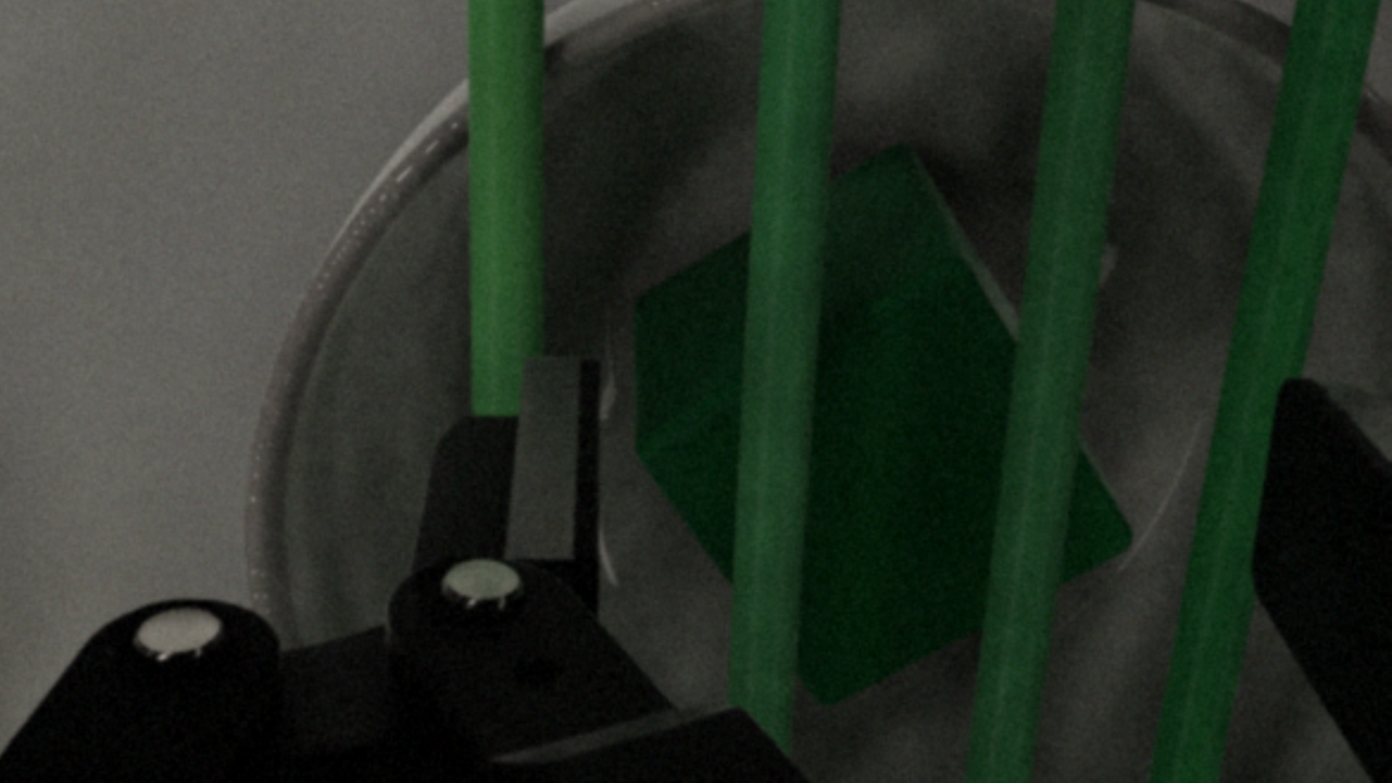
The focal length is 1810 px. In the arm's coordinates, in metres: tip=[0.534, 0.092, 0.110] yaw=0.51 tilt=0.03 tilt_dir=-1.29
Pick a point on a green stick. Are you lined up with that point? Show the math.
Green stick: at (779, 367)
Going straight down, the gripper lands at: (806, 102)
Error right in the picture: about -0.010 m
Error up in the picture: about -0.006 m
Picture right, in the arm's axes = (cos(yaw), sin(yaw)) = (cos(0.51), sin(0.51)) = (0.873, 0.488)
Picture up, in the arm's axes = (-sin(yaw), cos(yaw)) = (-0.488, 0.873)
Move = error right * picture right + error up * picture up = -0.010 * (0.873, 0.488) + (-0.006) * (-0.488, 0.873) = (-0.006, -0.010) m
Target = tip + move = (0.534, 0.092) + (-0.006, -0.010) = (0.528, 0.082) m
Length of the move = sqrt((-0.006)^2 + (-0.010)^2) = 0.012 m
Lined up (within 0.02 m)? 0.012 < 0.02, so yes
